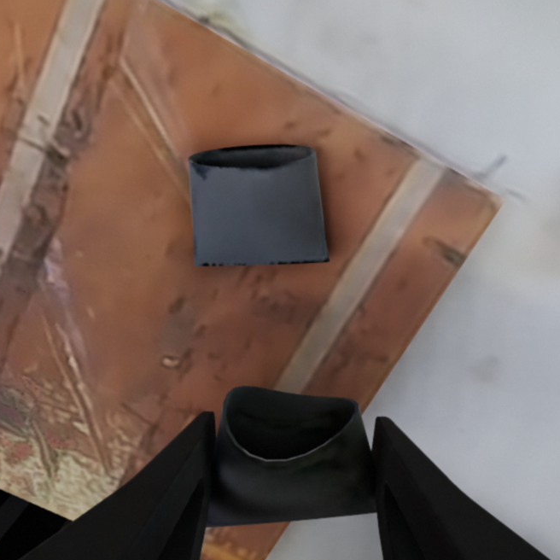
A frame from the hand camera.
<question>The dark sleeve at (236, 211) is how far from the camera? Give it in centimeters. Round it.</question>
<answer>The camera is 11 cm from the dark sleeve at (236, 211).</answer>
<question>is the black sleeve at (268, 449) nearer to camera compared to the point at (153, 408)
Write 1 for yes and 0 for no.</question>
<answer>1</answer>
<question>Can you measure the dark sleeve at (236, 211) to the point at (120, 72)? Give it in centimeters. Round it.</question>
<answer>Around 6 cm.</answer>
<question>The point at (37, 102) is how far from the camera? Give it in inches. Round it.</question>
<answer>5 in from the camera.</answer>
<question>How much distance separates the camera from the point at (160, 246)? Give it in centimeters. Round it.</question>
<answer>The camera is 13 cm from the point at (160, 246).</answer>
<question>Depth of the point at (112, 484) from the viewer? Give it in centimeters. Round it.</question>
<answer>Its depth is about 16 cm.</answer>
